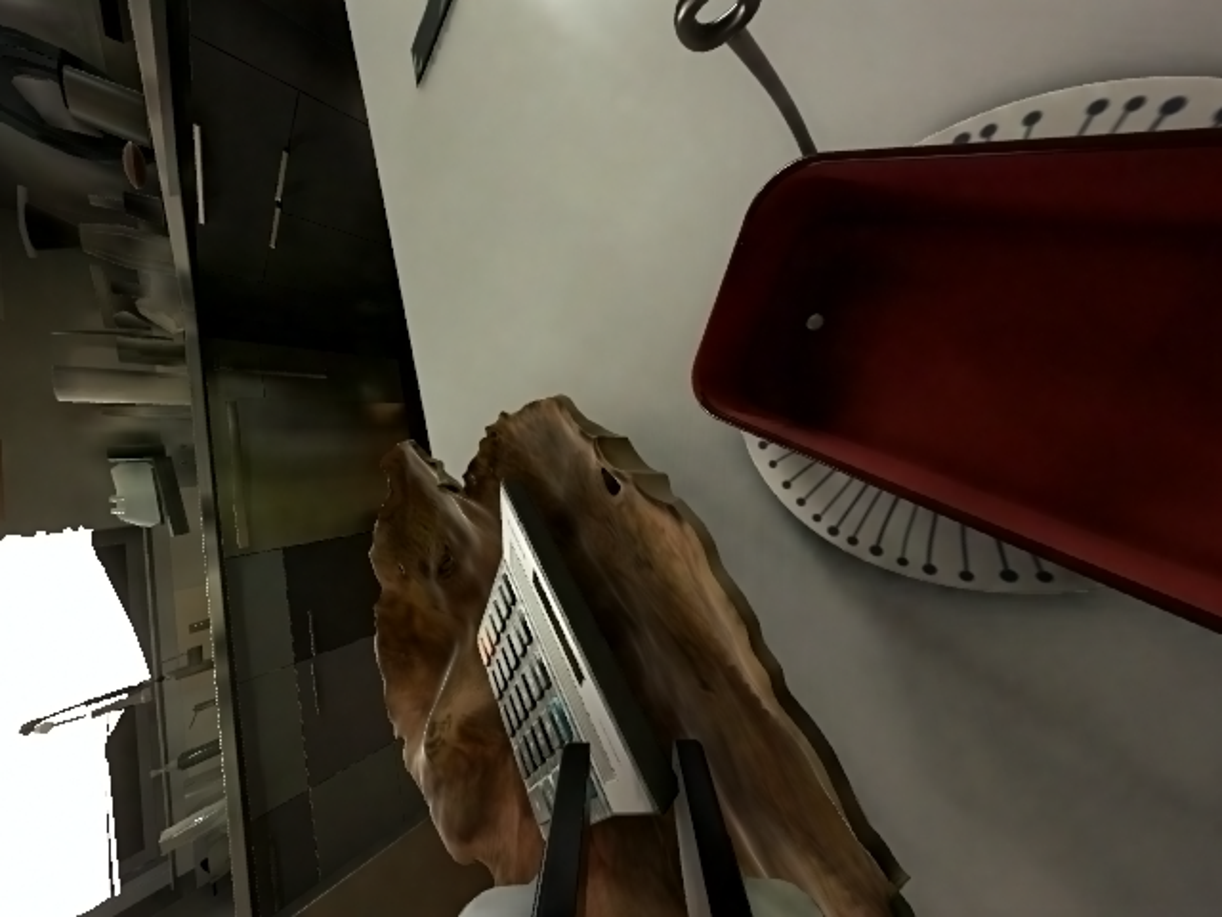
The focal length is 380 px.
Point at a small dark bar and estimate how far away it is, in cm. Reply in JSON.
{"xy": [430, 35], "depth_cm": 25.7}
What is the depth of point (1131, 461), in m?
0.055
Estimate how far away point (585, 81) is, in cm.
16.7
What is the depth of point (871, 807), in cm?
10.9
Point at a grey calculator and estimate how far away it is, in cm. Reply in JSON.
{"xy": [533, 671], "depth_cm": 15.3}
